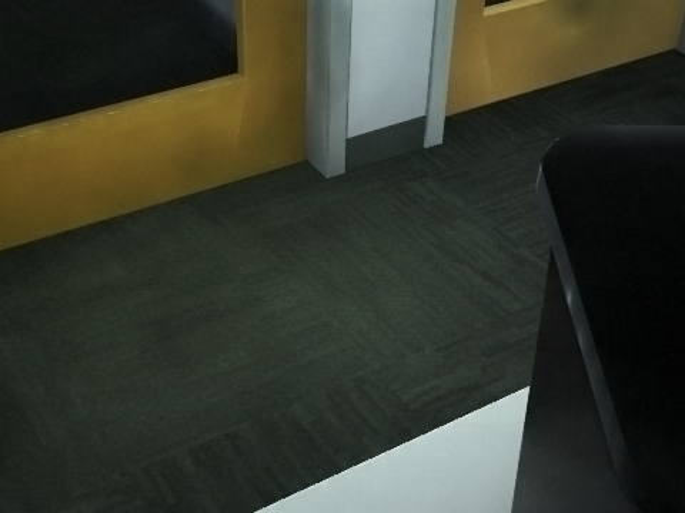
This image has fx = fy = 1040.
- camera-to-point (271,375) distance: 194 cm
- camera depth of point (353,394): 191 cm
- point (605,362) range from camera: 19 cm
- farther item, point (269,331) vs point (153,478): Point (269,331)
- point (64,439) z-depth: 179 cm
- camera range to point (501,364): 198 cm
